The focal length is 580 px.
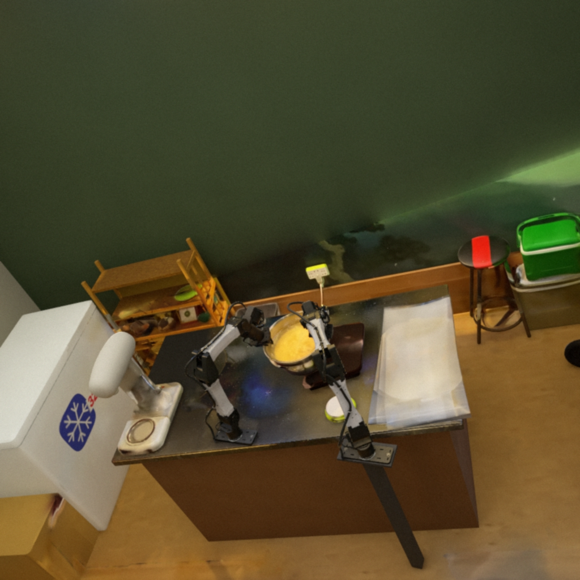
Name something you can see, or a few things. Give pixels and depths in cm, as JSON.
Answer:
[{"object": "green cooler box", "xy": [544, 251], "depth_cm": 321.5}, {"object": "white appliance", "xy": [152, 432], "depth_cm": 271.4}]

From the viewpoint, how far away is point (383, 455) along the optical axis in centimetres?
220.5

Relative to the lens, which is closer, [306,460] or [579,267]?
[306,460]

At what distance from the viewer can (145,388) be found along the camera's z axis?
2757 mm

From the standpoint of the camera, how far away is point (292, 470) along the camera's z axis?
2702mm

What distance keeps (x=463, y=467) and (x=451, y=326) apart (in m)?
0.65

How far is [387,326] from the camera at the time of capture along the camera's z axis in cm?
274.5

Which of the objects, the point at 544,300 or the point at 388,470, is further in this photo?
the point at 544,300

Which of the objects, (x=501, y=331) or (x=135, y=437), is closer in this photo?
(x=135, y=437)

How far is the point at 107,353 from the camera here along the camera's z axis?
2560 mm

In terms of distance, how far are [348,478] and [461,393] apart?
0.74 metres

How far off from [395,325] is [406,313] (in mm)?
89

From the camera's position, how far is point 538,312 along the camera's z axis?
3.50 metres

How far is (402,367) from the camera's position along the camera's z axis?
2503 millimetres

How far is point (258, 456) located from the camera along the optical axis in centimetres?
266.2

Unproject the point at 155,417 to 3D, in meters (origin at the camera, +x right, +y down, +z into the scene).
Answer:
(-0.645, 0.612, 2.786)

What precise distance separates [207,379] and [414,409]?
0.84 m

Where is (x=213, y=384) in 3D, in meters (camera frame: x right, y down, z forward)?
(-0.310, 0.383, 2.363)
